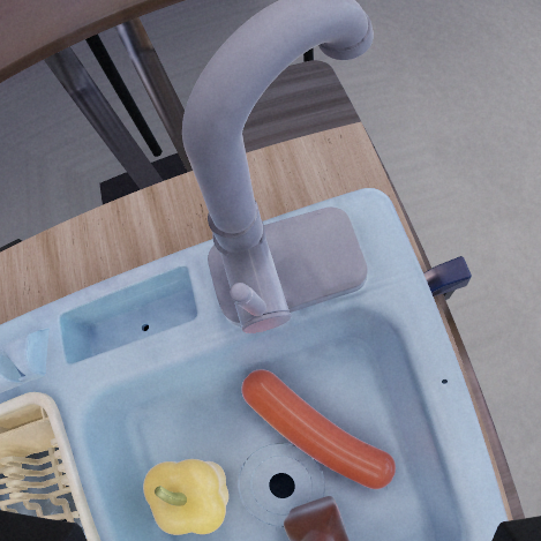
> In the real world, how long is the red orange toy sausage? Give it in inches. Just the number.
4.5
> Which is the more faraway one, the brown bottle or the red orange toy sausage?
red orange toy sausage
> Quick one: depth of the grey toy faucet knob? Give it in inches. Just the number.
8.4
